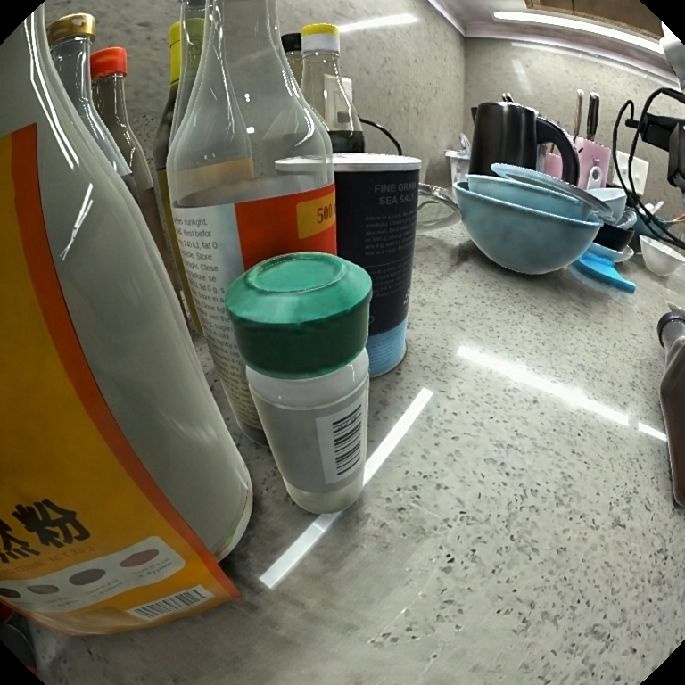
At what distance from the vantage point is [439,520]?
13.1cm

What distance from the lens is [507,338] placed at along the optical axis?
0.813 feet

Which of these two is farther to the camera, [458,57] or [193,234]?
[458,57]

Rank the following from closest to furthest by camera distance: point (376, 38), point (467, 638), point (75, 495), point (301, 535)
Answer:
point (75, 495), point (467, 638), point (301, 535), point (376, 38)

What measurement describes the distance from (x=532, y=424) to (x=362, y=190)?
0.175m

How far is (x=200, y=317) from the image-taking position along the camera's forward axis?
12.4 centimetres

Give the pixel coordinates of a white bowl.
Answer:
(666,260)

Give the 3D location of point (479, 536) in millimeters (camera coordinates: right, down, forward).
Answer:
(67, 94, 122)

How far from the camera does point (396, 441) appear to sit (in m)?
0.172

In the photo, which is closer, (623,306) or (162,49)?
(162,49)

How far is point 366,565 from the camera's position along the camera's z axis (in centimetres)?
11.6

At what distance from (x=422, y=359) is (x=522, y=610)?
0.589ft

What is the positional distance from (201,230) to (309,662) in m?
0.170

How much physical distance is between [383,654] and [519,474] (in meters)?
0.119

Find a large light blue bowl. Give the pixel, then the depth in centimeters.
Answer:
(533, 251), 29.9 centimeters

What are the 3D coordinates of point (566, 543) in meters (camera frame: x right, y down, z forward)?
(0.116, 0.104, 0.108)

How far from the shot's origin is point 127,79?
6.78 inches

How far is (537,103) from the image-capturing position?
0.665 meters

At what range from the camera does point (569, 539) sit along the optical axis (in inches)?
4.30
